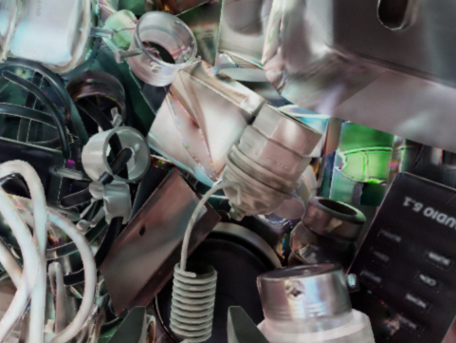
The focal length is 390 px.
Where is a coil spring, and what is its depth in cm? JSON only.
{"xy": [196, 296], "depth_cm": 16.4}
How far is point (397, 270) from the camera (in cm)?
16.2
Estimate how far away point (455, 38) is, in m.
0.12
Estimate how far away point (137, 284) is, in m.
0.18
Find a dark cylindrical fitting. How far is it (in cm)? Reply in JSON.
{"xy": [332, 220], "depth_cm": 16.9}
